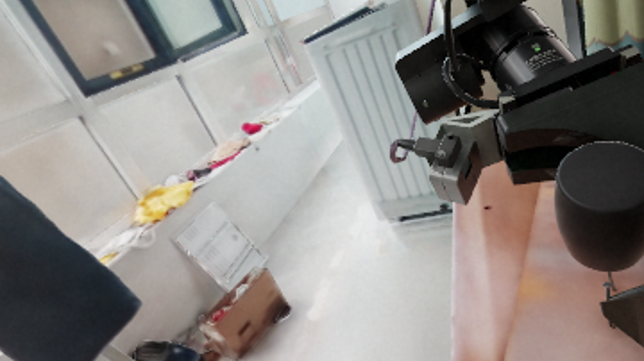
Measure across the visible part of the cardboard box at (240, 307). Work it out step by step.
Real span: about 20.9 cm
Edge pixels: (227, 293), (263, 332)
Apparent span = sqrt((263 - 227)^2 + (332 - 293)^2) = 53 px
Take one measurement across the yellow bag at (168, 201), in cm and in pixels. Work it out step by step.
Real span: about 23.9 cm
Edge pixels: (136, 207), (187, 199)
Apparent span = sqrt((187 - 136)^2 + (207 - 199)^2) = 52 px
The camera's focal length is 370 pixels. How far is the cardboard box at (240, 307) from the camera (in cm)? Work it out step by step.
Distance = focal length * real span / apparent span = 370 * 20.9 / 53 = 145.9 cm
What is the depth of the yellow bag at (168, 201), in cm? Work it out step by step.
Distance = focal length * real span / apparent span = 370 * 23.9 / 52 = 170.1 cm
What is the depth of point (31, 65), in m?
1.463
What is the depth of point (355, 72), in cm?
145.0
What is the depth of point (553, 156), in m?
0.277
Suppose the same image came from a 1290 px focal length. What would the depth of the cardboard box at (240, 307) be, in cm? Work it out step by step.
Distance = focal length * real span / apparent span = 1290 * 20.9 / 53 = 508.7 cm
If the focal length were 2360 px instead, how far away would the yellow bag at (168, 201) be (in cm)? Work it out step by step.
Distance = focal length * real span / apparent span = 2360 * 23.9 / 52 = 1084.7 cm
